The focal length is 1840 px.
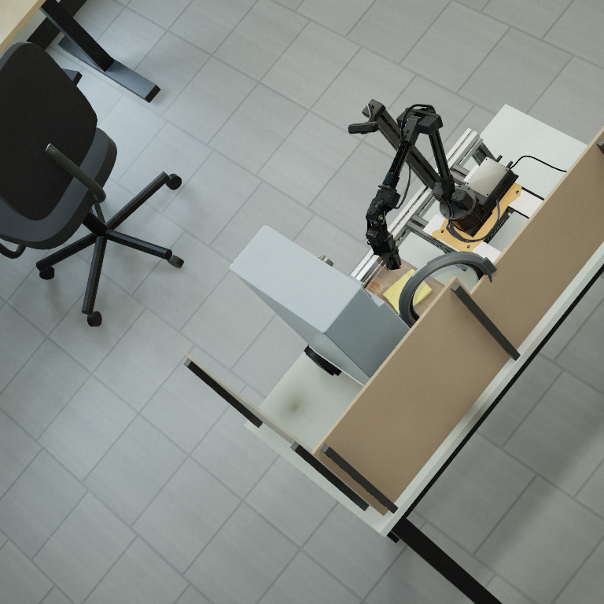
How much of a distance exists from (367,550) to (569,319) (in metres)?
0.927

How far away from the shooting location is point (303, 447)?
14.317 ft

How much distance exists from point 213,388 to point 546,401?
119.5 centimetres

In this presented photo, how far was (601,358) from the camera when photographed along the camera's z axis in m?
5.451

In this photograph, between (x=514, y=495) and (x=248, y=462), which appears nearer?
(x=514, y=495)

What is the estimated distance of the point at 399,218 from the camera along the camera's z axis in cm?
488.9

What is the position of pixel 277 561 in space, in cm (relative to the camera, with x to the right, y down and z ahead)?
(-7.7, 80.4, 567.5)

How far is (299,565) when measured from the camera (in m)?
5.626

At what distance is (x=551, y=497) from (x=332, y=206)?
58.14 inches

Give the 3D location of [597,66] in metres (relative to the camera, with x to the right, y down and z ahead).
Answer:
(0.968, -0.772, 6.019)

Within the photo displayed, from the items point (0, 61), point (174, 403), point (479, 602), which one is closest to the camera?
point (479, 602)

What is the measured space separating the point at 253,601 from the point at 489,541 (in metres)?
0.794

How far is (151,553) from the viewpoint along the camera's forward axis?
19.499ft

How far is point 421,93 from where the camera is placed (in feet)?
20.851

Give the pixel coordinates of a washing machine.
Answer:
[351, 338]

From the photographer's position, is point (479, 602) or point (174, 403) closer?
point (479, 602)

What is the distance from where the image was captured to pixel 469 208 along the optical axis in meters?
4.582

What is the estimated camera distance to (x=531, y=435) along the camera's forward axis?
5.440 metres
